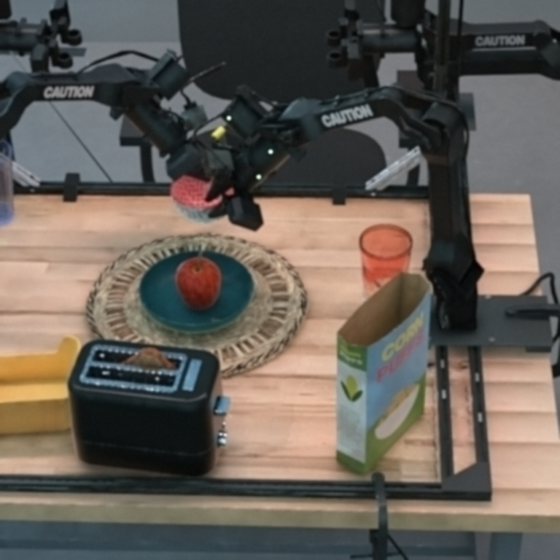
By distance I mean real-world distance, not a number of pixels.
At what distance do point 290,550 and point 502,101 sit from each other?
2026mm

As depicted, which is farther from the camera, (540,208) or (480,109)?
(480,109)

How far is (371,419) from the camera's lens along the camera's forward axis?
2.32 m

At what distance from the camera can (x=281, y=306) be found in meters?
2.67

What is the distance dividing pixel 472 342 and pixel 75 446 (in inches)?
26.33

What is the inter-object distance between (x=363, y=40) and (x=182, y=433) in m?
0.98

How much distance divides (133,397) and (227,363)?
304 mm

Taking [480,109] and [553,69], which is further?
[480,109]

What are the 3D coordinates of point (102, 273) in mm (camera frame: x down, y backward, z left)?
(-11, -2752, 311)

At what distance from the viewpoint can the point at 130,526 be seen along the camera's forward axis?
2.98 metres

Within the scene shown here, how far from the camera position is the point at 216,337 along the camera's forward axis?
2.62 metres

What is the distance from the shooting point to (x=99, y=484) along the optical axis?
2358 millimetres

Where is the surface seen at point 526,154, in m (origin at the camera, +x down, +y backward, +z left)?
(-0.348, -4.374, -0.686)

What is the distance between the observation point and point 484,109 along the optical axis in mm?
4551

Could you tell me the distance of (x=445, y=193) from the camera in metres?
2.45

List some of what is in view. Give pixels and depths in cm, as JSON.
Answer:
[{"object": "black toaster", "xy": [178, 402], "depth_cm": 228.8}, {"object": "cereal box", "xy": [375, 388], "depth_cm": 228.7}, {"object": "round woven placemat", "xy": [256, 307], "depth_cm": 267.9}, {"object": "red apple", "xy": [189, 275], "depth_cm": 261.5}]

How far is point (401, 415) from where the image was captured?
7.898ft

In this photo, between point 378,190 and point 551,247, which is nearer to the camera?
point 378,190
